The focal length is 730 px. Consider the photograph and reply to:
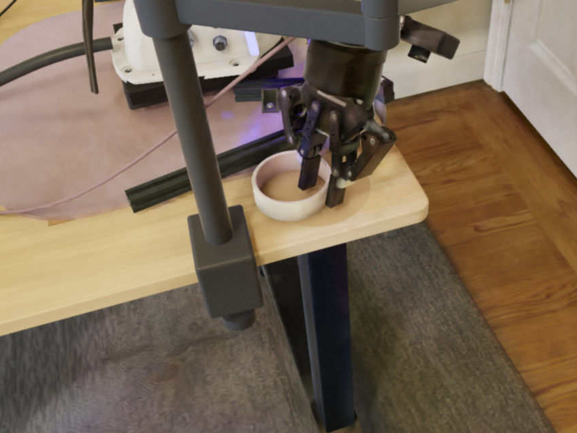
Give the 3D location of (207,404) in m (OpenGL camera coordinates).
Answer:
(-0.168, -0.389, -1.519)

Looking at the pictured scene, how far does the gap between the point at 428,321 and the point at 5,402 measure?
93.0 cm

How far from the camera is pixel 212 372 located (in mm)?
1573

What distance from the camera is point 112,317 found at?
1.704 metres

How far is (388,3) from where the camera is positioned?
478 mm

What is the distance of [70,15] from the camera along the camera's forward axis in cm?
110.3

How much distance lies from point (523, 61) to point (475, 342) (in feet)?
2.808

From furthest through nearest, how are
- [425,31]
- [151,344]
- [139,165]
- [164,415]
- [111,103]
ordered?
1. [151,344]
2. [164,415]
3. [111,103]
4. [139,165]
5. [425,31]

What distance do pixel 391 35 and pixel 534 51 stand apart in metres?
1.577

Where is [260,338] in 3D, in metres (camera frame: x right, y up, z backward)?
(-0.063, -0.271, -1.624)

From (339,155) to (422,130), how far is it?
1.428 metres

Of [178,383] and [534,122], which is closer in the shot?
[178,383]

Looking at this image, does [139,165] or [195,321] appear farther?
[195,321]

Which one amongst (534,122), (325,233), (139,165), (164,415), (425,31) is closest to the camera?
(425,31)

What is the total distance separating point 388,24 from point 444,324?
1.206 m

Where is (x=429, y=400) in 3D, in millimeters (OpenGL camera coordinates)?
(285, -372, -1478)

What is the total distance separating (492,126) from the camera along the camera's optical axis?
81.58 inches

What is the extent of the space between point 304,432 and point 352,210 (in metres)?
0.812

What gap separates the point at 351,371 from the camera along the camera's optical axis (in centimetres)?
123.6

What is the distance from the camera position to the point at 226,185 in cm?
81.5

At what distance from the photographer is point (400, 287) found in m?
1.687

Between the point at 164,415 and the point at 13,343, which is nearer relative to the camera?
the point at 164,415

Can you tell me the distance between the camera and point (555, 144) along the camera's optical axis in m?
1.940
